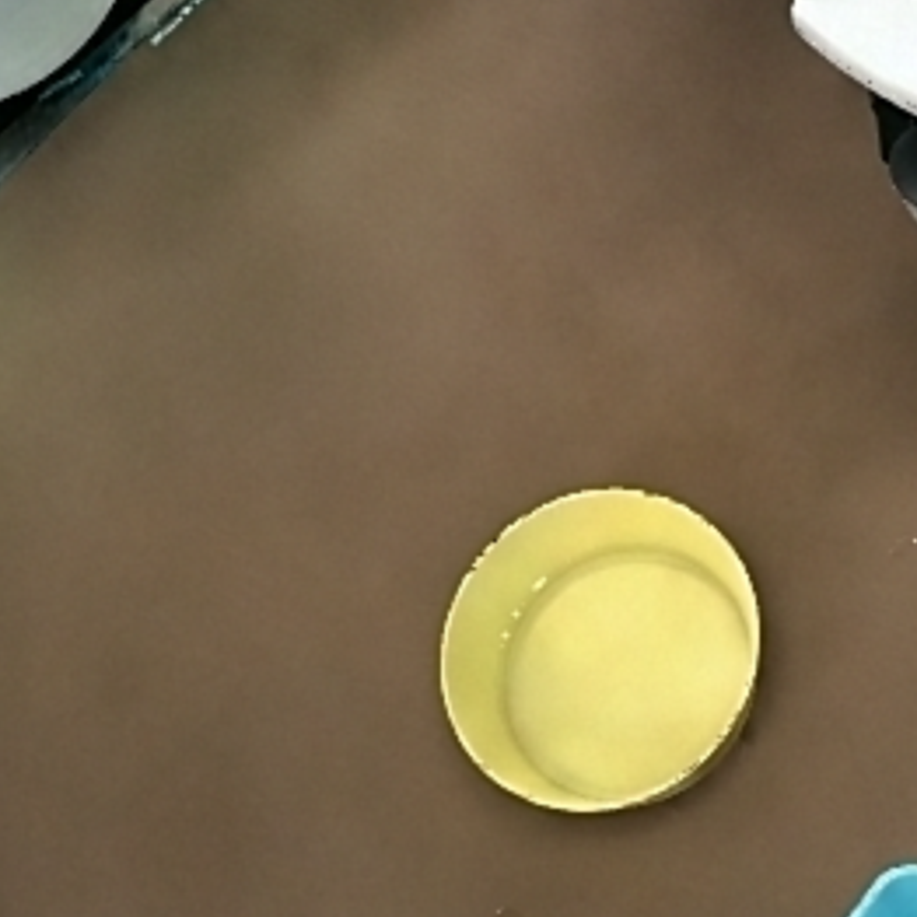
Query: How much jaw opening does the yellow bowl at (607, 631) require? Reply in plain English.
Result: The yellow bowl at (607, 631) measures 11.7 centimetres across.
